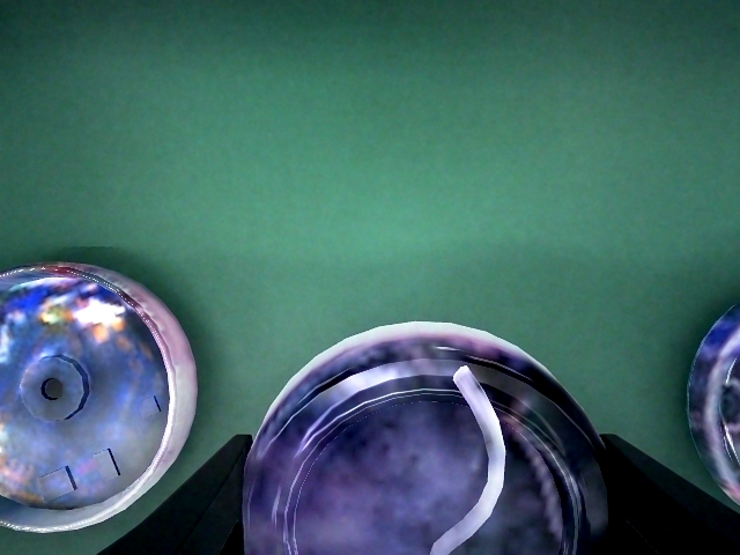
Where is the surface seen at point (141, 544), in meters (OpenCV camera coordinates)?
(-0.027, 0.031, 0.073)

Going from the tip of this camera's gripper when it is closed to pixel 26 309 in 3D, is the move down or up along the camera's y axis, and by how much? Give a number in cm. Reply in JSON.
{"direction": "up", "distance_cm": 2.5}

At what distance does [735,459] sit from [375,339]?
99 millimetres

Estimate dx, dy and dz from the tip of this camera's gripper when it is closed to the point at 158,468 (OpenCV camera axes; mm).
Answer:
(-59, 12, 35)

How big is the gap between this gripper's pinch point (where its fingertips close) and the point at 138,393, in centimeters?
7.7

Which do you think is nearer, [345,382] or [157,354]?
[345,382]

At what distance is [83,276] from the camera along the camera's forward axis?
0.146 metres

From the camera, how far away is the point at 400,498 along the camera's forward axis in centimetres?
10.2

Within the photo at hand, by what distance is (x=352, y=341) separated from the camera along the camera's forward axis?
10.8 centimetres

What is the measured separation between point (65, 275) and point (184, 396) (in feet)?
0.133

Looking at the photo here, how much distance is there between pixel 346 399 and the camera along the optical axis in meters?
0.099

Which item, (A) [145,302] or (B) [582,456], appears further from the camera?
(A) [145,302]

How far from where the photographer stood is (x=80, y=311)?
0.504 ft

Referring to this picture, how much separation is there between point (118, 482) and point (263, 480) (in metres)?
0.070

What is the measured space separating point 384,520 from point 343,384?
0.080 feet

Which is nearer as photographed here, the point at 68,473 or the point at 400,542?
the point at 400,542

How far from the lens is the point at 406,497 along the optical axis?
102 mm

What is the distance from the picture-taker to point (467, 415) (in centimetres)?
10.0

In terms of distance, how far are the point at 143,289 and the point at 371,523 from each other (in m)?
0.086

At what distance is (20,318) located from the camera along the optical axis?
0.505 ft

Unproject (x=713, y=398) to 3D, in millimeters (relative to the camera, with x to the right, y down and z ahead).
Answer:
(81, 28, 147)

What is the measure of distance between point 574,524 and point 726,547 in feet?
0.103

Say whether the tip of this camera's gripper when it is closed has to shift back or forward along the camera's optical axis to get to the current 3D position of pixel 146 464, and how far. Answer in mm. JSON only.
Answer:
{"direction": "forward", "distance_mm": 39}

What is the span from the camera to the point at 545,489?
102mm

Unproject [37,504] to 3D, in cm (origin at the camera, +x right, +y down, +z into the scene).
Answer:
(-8.1, 5.5, 15.3)
